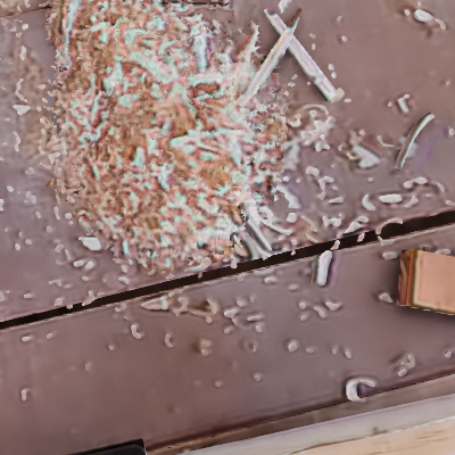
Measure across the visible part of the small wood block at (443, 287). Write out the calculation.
Physical size ≈ 3.6 cm
Endpoints: (439, 312), (449, 256)
Size in the image = √((449 - 439)² + (312 - 256)²) = 57 px
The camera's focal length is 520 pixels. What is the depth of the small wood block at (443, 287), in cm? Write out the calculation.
Distance from the camera = focal length · physical size / size in the image = 520 · 3.6 / 57 = 32.8 cm
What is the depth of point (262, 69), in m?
0.341
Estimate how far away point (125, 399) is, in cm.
31.7
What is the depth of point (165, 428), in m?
0.316
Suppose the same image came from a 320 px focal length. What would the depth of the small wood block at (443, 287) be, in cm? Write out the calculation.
Distance from the camera = focal length · physical size / size in the image = 320 · 3.6 / 57 = 20.2 cm
